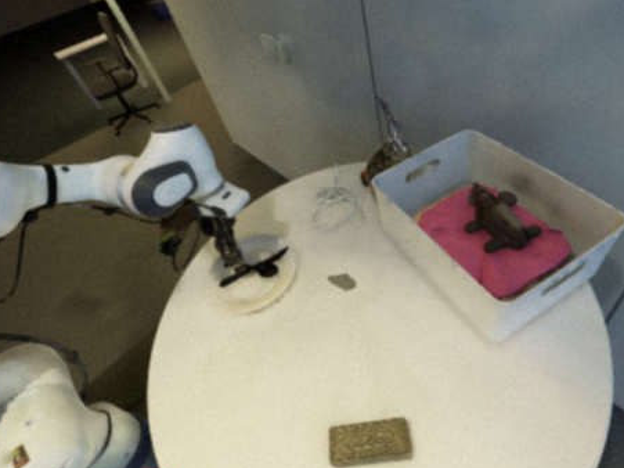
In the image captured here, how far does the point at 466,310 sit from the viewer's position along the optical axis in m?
0.661

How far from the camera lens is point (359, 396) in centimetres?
65.9

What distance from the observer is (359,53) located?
1.293 meters

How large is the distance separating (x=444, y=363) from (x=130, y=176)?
0.622 metres

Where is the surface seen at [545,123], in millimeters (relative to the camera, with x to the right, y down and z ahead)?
(631, -297, 896)

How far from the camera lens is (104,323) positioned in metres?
2.402

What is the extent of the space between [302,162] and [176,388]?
184.9cm

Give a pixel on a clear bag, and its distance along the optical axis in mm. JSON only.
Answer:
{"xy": [397, 151], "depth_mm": 778}

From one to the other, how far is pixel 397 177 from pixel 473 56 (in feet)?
1.523

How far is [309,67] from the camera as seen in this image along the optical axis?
5.313ft

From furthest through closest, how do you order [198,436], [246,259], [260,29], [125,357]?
[260,29] → [125,357] → [246,259] → [198,436]

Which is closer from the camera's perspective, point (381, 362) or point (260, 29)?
point (381, 362)

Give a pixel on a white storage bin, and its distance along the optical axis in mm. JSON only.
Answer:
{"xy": [466, 150], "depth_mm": 845}

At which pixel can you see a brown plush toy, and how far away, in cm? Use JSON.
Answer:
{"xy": [504, 226], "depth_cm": 63.8}

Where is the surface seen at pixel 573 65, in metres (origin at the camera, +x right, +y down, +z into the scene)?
(0.607, -0.389, 0.753)

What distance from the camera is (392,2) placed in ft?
3.375

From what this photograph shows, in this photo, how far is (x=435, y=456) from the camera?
1.885 ft

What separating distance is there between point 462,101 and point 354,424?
0.942m

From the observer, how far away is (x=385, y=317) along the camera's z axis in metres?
0.739

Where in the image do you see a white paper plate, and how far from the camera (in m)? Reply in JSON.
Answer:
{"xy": [248, 298], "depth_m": 0.857}

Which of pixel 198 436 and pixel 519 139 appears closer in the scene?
pixel 198 436
